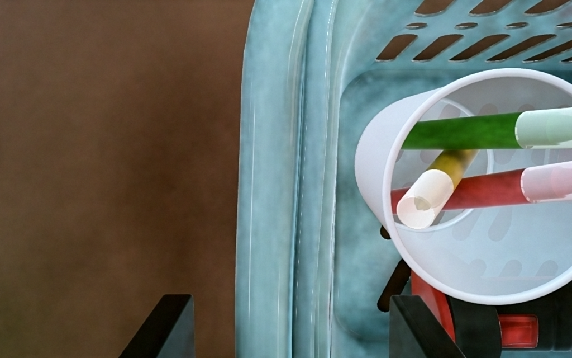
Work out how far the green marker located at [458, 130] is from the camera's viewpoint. Roughly 18.8 centimetres
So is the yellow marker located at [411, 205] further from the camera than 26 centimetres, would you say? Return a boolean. False
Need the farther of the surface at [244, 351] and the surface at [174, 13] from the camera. The surface at [174, 13]
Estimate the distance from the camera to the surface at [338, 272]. Roughly 26.5 centimetres
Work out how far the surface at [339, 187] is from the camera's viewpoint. Roughly 25.7 centimetres
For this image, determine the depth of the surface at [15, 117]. Roughly 26.1 centimetres
